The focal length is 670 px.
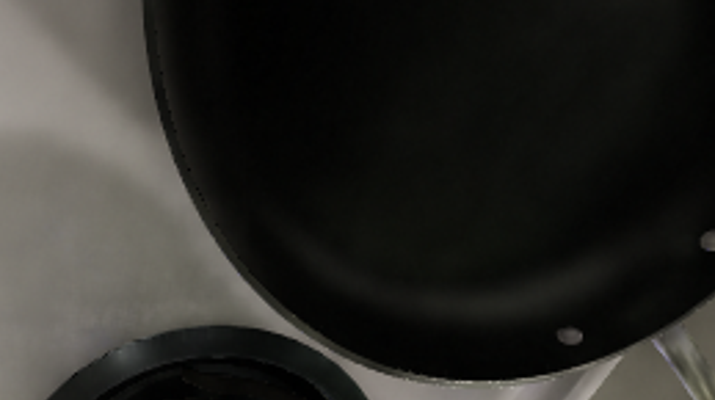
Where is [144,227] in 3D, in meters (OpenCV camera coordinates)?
(-0.089, 0.012, 0.268)

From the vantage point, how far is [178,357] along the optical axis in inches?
10.98

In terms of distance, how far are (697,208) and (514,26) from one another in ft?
0.376

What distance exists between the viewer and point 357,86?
10.56 inches

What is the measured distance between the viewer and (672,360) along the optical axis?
0.985 ft

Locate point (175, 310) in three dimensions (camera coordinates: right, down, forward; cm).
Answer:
(-8.0, 4.8, 27.9)

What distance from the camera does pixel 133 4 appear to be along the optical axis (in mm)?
251

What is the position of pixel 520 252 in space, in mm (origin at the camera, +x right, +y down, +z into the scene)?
(68, 25, 310)

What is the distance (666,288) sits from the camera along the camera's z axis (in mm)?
301

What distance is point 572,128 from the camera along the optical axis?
0.305m

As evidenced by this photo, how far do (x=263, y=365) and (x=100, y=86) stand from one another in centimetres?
14.4

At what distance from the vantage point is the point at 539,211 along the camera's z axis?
30.9 centimetres

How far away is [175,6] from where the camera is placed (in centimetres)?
22.3

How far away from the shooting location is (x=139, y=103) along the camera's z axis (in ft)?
0.848
